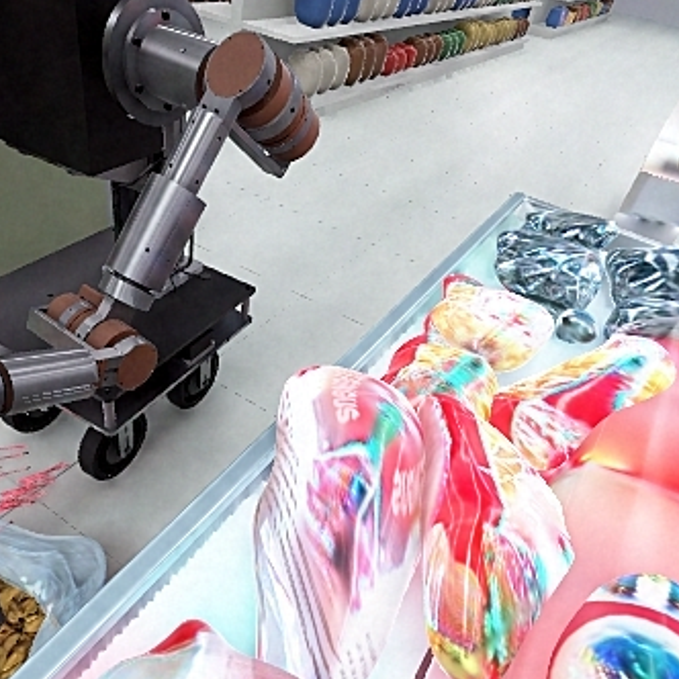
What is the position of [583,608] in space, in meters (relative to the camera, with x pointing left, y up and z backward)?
(-0.138, -0.156, -0.325)

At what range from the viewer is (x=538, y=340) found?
613mm

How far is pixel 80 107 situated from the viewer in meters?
0.833

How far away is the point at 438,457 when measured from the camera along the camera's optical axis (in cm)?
36.8

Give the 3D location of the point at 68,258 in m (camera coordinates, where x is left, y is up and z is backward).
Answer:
(0.671, 0.192, -1.348)

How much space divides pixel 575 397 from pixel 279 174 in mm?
494

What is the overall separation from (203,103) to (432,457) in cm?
52.0

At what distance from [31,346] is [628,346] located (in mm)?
1026

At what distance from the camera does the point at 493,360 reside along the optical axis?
1.897ft

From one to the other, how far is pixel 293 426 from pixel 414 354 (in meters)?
0.190

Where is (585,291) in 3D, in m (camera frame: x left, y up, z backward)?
(-0.307, 0.055, -0.754)

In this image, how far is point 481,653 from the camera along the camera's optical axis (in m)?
0.285

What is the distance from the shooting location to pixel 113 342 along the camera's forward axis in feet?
2.114

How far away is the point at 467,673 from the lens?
0.284m

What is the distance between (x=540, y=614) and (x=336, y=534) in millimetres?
127

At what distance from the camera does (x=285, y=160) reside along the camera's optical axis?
79.7 cm

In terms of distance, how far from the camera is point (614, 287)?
81.5 centimetres

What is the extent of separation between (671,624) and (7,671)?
696mm
